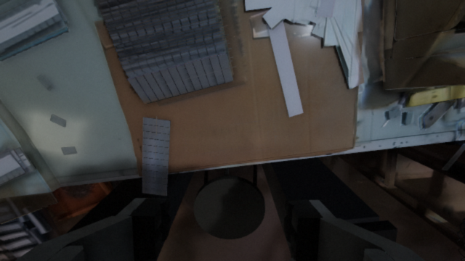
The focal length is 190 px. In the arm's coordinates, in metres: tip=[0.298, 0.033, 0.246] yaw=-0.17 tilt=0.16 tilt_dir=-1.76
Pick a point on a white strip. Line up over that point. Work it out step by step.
White strip: at (279, 48)
Where the gripper would land: (231, 121)
Gap right in the picture: about 0.062 m
Gap up in the picture: about 0.101 m
Picture right, in the arm's axes = (cos(yaw), sin(yaw)) = (cos(-0.17), sin(-0.17)) = (0.986, -0.169)
Picture up, in the arm's axes = (-sin(yaw), cos(yaw)) = (0.169, 0.986)
Move = gap right * picture right + gap up * picture up = 0.062 * (0.986, -0.169) + 0.101 * (0.169, 0.986) = (0.078, 0.089) m
Target = tip + move = (0.298, 0.033) + (0.078, 0.089) = (0.376, 0.122) m
Length of the move = sqrt(0.078^2 + 0.089^2) = 0.118 m
Lined up before the move (within 0.02 m)? 0.118 >= 0.02, so no
